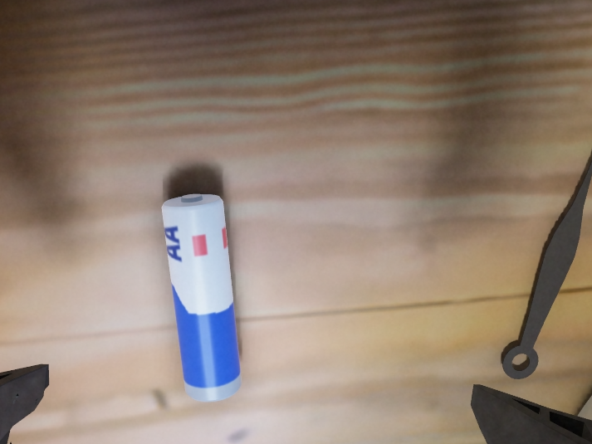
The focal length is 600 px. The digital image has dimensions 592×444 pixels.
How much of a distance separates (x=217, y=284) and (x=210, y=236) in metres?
0.012

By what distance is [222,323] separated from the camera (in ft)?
0.458

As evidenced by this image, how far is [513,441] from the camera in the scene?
0.101 metres

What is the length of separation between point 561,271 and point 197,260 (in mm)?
98

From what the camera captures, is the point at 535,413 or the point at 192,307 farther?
the point at 192,307

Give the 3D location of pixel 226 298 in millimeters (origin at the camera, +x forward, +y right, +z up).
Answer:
(140, -17, -18)

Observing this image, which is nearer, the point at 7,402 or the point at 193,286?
the point at 7,402

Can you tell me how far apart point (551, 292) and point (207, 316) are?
93 mm

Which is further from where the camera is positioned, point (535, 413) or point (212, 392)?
point (212, 392)

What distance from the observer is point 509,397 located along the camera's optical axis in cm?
10.8

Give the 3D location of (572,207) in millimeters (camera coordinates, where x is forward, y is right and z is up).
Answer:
(159, 72, 4)

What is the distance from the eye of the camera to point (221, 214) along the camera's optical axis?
0.448 feet

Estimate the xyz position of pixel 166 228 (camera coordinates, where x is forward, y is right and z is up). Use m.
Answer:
(0.135, -0.030, -0.002)

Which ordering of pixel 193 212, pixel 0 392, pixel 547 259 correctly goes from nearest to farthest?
pixel 0 392 < pixel 193 212 < pixel 547 259

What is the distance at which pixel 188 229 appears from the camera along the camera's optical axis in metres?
0.132

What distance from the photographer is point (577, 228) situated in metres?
0.161

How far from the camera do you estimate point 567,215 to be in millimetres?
160

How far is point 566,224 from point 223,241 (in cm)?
9.0

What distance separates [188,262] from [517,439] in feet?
0.245

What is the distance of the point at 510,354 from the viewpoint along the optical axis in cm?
16.7

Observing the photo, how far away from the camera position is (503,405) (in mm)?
106

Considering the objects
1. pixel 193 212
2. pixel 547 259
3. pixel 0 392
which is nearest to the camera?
pixel 0 392
